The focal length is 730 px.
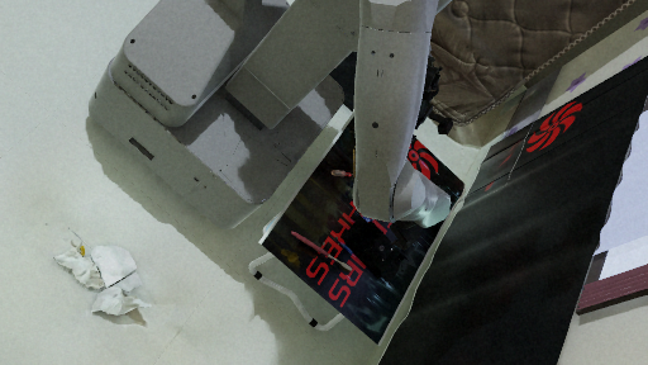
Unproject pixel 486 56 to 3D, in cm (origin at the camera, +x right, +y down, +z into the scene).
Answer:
(52.0, -40.3, 233.6)

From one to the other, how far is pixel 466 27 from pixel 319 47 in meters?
0.919

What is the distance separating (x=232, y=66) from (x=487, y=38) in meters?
0.933

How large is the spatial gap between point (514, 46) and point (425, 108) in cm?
61.4

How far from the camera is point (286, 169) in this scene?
73.28 inches

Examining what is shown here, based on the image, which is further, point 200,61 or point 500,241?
point 500,241

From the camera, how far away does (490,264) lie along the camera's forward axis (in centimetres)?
185.4

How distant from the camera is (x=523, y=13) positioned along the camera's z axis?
2.201 m

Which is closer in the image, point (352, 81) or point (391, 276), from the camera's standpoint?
point (391, 276)

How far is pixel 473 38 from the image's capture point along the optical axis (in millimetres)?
2319

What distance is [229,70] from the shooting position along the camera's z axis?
1.745 metres

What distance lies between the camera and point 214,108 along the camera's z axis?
182.0cm

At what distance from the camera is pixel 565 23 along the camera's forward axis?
217.3 centimetres

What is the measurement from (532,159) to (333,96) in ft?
2.032

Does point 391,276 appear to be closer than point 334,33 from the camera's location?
No

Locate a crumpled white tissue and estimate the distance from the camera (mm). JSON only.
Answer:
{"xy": [109, 295], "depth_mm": 1744}

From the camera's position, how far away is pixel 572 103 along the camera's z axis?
2.220 meters

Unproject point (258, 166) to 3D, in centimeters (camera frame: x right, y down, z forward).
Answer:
(-16.2, -3.9, 181.9)
